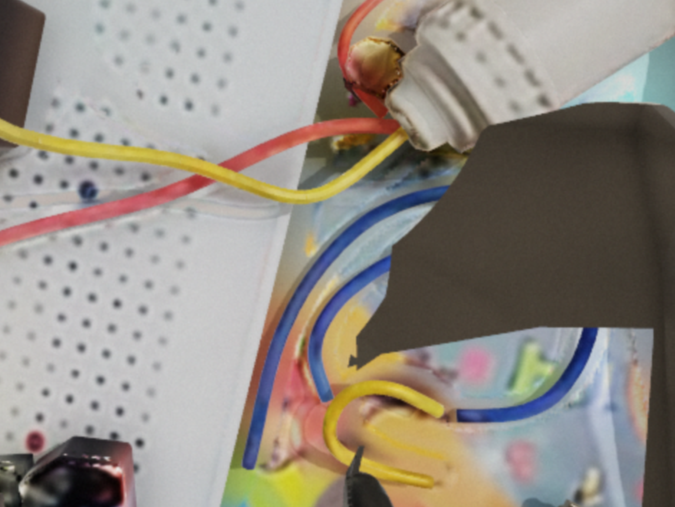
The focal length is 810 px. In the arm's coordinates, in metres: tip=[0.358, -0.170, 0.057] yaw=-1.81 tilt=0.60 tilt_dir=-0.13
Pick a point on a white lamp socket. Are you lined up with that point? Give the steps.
White lamp socket: at (539, 17)
Spot straight below the gripper: (214, 370)
Gap right in the picture: about 0.065 m
Gap up in the picture: about 0.075 m
Picture right, in the arm's axes = (cos(yaw), sin(yaw)) = (cos(-1.81), sin(-1.81)) = (-0.237, -0.972)
Picture up, in the arm's axes = (-sin(yaw), cos(yaw)) = (0.972, -0.237)
Move = gap right * picture right + gap up * picture up = 0.065 * (-0.237, -0.972) + 0.075 * (0.972, -0.237) = (0.057, -0.081) m
New position = tip + move = (0.358, -0.170) + (0.057, -0.081) = (0.415, -0.251) m
Distance to move = sqrt(0.057^2 + (-0.081)^2) = 0.099 m
Lined up (within 0.02 m)? 0.099 >= 0.02, so no
